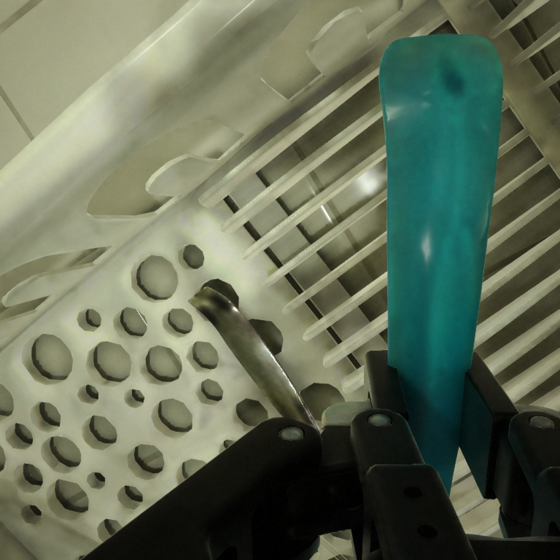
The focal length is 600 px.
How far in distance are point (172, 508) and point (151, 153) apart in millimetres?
224

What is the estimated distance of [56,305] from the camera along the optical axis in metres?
0.30

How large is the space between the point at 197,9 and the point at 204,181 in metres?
0.11

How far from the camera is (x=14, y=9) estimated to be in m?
0.29

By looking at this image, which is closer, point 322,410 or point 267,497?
point 267,497

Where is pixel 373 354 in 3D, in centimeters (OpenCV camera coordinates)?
(2.5, 2.0, 16.1)

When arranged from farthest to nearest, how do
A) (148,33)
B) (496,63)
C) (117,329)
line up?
(117,329), (148,33), (496,63)

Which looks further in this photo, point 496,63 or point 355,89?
point 355,89

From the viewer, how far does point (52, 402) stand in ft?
1.03

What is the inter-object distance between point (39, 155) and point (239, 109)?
73 millimetres

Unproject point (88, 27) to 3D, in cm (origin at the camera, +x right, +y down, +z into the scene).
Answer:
(-9.1, -12.0, 28.4)

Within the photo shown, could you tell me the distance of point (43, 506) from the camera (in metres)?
0.33

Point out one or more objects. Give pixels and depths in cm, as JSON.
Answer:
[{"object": "silver fork", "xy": [235, 328], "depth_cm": 28.4}, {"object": "teal plastic salad fork", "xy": [428, 118], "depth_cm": 14.1}, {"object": "white dish rack", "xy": [135, 99], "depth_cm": 17.3}]

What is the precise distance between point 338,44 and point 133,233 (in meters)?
0.12

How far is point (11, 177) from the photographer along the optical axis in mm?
183

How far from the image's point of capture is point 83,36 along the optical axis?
11.23 inches

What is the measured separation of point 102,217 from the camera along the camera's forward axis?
8.86 inches

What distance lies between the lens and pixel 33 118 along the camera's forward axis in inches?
11.69
